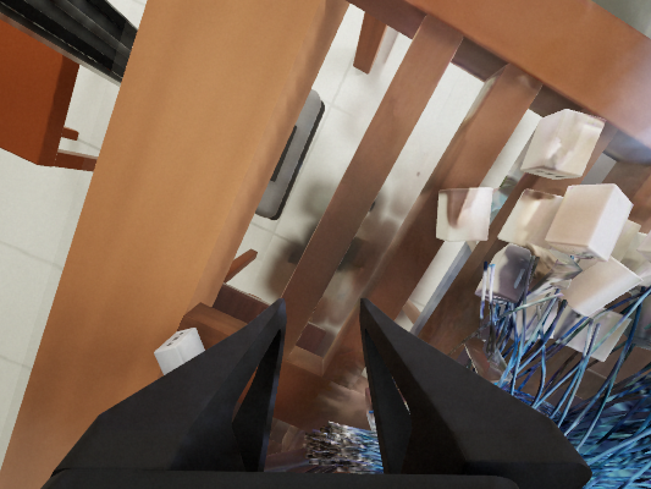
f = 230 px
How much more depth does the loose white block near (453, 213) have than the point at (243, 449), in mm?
about 67 millimeters

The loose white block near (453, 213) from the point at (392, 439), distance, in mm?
about 120 millimeters

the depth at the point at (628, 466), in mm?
about 147 millimeters

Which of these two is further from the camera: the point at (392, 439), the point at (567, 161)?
the point at (567, 161)

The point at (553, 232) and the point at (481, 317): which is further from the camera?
the point at (481, 317)

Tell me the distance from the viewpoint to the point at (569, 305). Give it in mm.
about 143 millimeters

